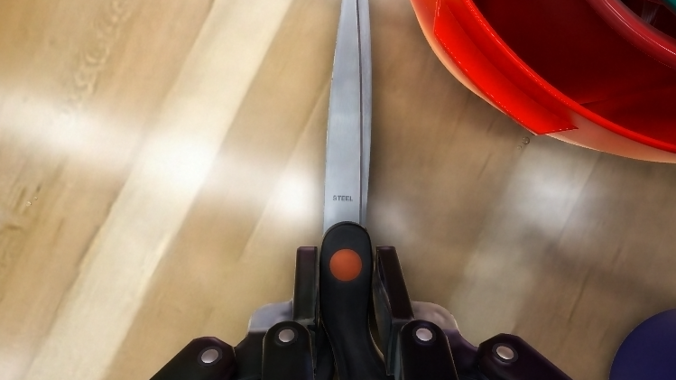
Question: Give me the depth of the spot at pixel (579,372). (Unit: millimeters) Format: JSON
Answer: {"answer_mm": 173}

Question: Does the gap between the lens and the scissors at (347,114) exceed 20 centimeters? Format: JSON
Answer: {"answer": false}

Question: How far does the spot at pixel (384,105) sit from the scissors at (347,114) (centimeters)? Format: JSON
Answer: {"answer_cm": 2.2}

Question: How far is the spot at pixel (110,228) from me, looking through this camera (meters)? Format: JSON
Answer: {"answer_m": 0.163}

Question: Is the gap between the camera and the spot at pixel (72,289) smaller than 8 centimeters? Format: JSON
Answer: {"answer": false}

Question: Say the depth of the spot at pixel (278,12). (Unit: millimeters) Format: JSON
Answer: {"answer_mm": 159}

